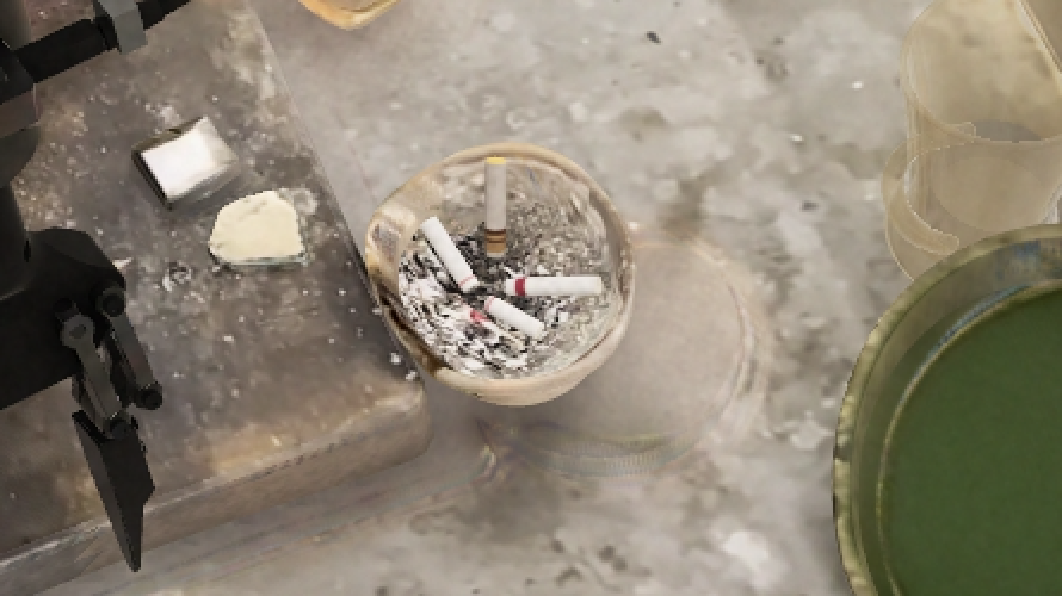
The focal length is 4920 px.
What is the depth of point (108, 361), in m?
1.517
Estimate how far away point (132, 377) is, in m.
1.495
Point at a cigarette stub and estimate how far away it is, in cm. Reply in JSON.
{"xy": [497, 170], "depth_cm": 166.5}
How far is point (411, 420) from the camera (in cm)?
163.6
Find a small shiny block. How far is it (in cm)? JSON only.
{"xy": [163, 165], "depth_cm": 166.6}
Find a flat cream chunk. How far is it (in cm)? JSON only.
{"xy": [261, 237], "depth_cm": 165.8}
